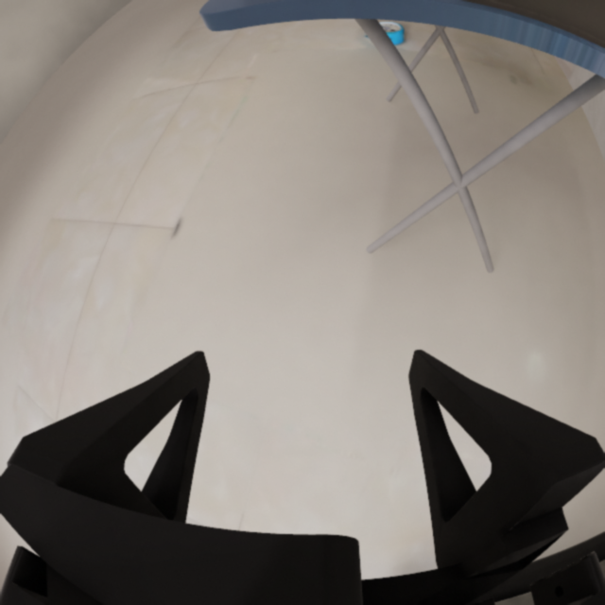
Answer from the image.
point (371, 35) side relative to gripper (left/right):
right
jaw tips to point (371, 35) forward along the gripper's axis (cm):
15.7
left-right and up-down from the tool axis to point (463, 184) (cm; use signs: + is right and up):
+17.6, +4.1
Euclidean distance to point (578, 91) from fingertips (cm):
29.5
